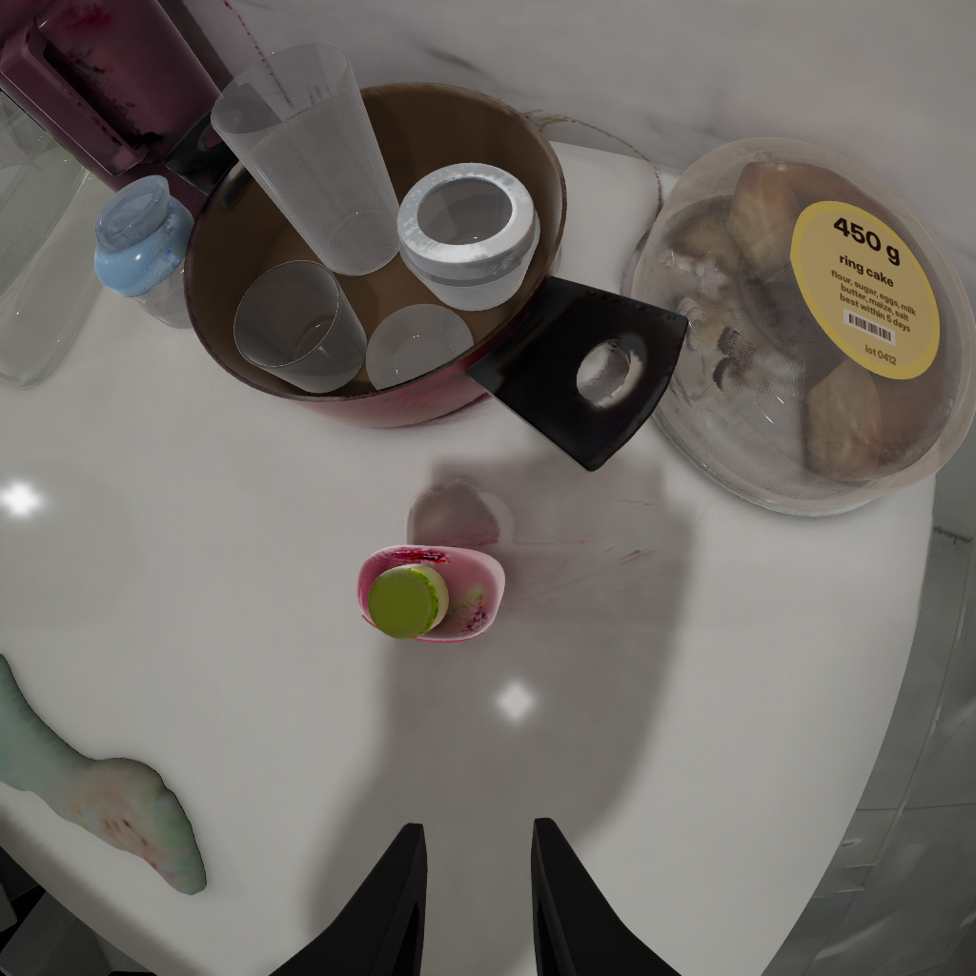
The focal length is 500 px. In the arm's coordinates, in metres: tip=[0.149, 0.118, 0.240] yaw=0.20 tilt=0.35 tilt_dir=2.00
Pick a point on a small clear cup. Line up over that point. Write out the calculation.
Small clear cup: at (314, 329)
Where the gripper would land: (512, 660)
Offset right in the picture ≈ -0.110 m
Offset up in the picture ≈ 0.177 m
Picture right, in the arm's axes = (cos(yaw), sin(yaw)) = (cos(0.20), sin(0.20)) = (0.980, 0.199)
Picture up, in the arm's axes = (-sin(yaw), cos(yaw)) = (-0.199, 0.980)
Move = offset right × picture right + offset up × picture up = -0.110 × (0.980, 0.199) + 0.177 × (-0.199, 0.980) = (-0.143, 0.152) m
Goal = tip + move = (0.149, 0.118) + (-0.143, 0.152) = (0.006, 0.270) m
Distance to move = √((-0.143)² + 0.152²) = 0.209 m
Lined up before moving (within 0.02 m)? 0.209 ≥ 0.02, so no
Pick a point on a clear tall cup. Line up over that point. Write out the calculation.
Clear tall cup: at (322, 118)
Where the gripper would land: (512, 660)
Offset right in the picture ≈ -0.064 m
Offset up in the picture ≈ 0.213 m
Picture right, in the arm's axes = (cos(yaw), sin(yaw)) = (cos(0.20), sin(0.20)) = (0.980, 0.199)
Picture up, in the arm's axes = (-sin(yaw), cos(yaw)) = (-0.199, 0.980)
Move = offset right × picture right + offset up × picture up = -0.064 × (0.980, 0.199) + 0.213 × (-0.199, 0.980) = (-0.105, 0.196) m
Goal = tip + move = (0.149, 0.118) + (-0.105, 0.196) = (0.044, 0.314) m
Distance to move = √((-0.105)² + 0.196²) = 0.222 m
Lined up before moving (within 0.02 m)? 0.222 ≥ 0.02, so no
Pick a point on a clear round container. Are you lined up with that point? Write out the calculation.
Clear round container: at (665, 426)
Where the gripper would land: (512, 660)
Offset right in the picture ≈ 0.077 m
Offset up in the picture ≈ 0.115 m
Picture right, in the arm's axes = (cos(yaw), sin(yaw)) = (cos(0.20), sin(0.20)) = (0.980, 0.199)
Picture up, in the arm's axes = (-sin(yaw), cos(yaw)) = (-0.199, 0.980)
Move = offset right × picture right + offset up × picture up = 0.077 × (0.980, 0.199) + 0.115 × (-0.199, 0.980) = (0.053, 0.128) m
Goal = tip + move = (0.149, 0.118) + (0.053, 0.128) = (0.202, 0.246) m
Distance to move = √(0.053² + 0.128²) = 0.139 m
Lined up (within 0.02 m)? 0.139 ≥ 0.02, so no
